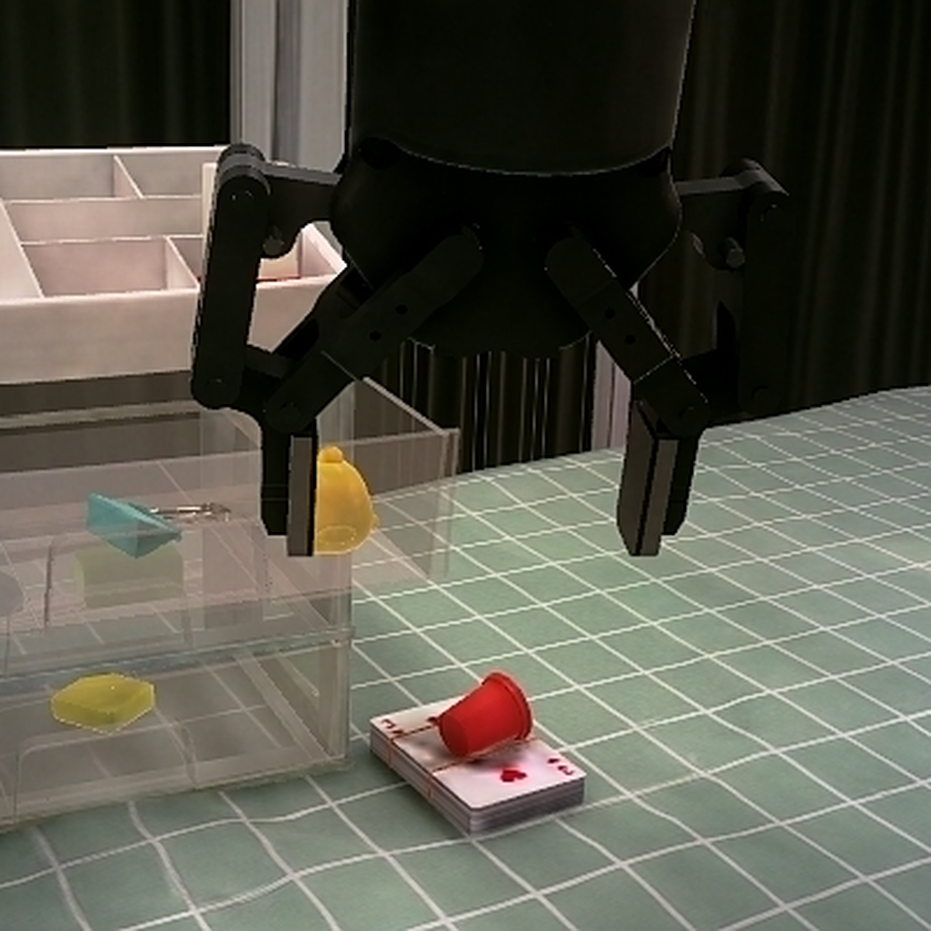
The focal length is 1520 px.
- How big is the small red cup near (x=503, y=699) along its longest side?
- Around 1.5 inches, longest side.
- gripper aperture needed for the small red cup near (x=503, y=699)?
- The small red cup near (x=503, y=699): about 1.0 inches.
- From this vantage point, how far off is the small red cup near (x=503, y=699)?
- 24.6 inches.
